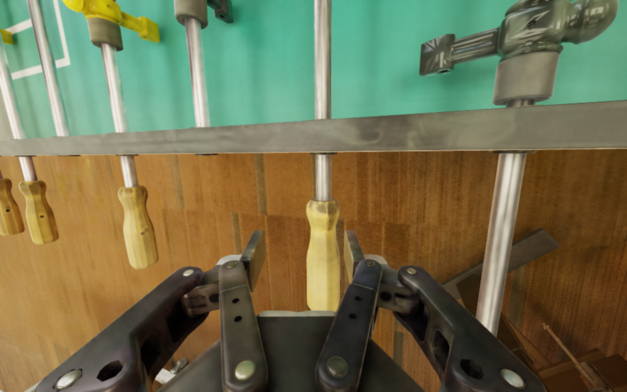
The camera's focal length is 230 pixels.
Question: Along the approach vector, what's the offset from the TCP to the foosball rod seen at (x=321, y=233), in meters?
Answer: Approximately 0.059 m.

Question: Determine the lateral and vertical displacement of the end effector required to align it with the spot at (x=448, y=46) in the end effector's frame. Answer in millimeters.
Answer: In the end effector's frame, pointing the fingers straight at the spot at (x=448, y=46) calls for a shift of 114 mm right and 138 mm up.

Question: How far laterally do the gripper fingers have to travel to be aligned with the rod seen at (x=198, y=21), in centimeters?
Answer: That's 11.8 cm left.

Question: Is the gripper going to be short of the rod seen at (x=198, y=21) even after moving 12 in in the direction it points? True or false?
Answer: false

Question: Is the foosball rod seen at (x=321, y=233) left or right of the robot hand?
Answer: right

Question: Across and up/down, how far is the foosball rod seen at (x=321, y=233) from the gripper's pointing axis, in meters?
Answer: It's 0.014 m right and 0.025 m down in the gripper's frame.

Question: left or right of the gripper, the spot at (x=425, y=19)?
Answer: I'm going with right.

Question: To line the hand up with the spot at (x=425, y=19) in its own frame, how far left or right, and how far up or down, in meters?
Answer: The alignment correction needed for the spot at (x=425, y=19) in the tool frame is 0.122 m right and 0.181 m up.

